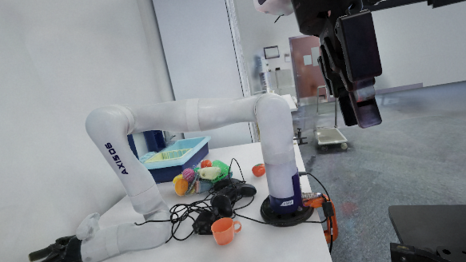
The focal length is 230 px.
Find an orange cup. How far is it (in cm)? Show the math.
Pixel: (223, 227)
Edges: (222, 218), (231, 240)
Size in the image = √((231 − 222)² + (240 − 218)²) = 24 px
Real size ≈ 6.2 cm
Depth = focal length × real size / size in the image = 230 × 6.2 / 24 = 59.4 cm
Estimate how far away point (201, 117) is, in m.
0.586
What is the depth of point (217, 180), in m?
0.879
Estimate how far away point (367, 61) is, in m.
0.200
